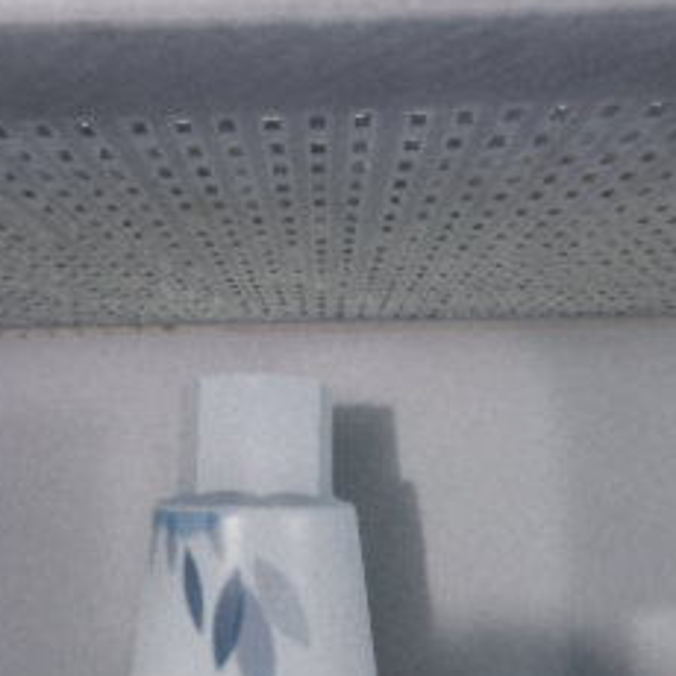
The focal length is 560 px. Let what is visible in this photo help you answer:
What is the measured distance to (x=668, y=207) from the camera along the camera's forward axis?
0.098 meters

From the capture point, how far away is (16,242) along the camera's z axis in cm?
9.9

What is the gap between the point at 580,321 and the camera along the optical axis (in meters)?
0.175

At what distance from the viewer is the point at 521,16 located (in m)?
0.054

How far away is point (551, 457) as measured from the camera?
17.0 cm

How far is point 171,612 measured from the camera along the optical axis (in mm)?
80

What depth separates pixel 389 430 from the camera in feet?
0.552

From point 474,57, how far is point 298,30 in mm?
17

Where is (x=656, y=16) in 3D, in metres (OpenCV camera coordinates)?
(0.026, -0.026, 0.056)

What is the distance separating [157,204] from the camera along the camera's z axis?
3.41 inches

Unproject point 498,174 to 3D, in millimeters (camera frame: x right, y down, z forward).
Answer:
(21, -21, 84)

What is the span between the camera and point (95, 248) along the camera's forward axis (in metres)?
0.104

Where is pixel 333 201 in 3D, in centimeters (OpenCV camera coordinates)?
(-0.2, -1.9, 8.9)
